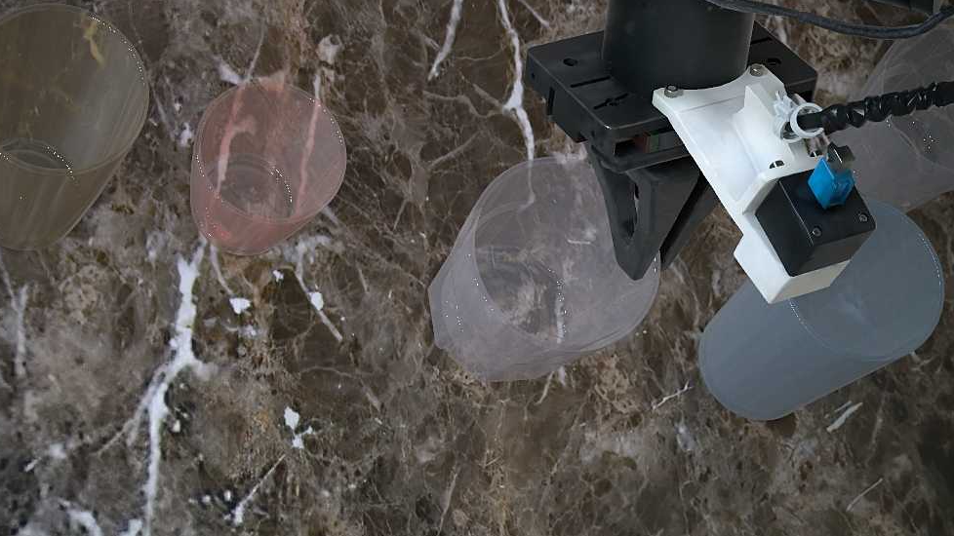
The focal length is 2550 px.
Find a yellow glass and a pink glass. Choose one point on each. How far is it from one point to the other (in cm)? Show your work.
Yellow glass: at (71, 69), depth: about 120.0 cm
Pink glass: at (262, 130), depth: about 127.1 cm
Difference across the image: about 8.9 cm
Depth difference = 127.1 - 120.0 = 7.1 cm
Distance = sqrt(difference across the image^2 + depth difference^2) = sqrt(8.9^2 + 7.1^2) = 11.4 cm
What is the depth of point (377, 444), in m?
1.269
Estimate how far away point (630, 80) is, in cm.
98.8
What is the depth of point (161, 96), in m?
1.300
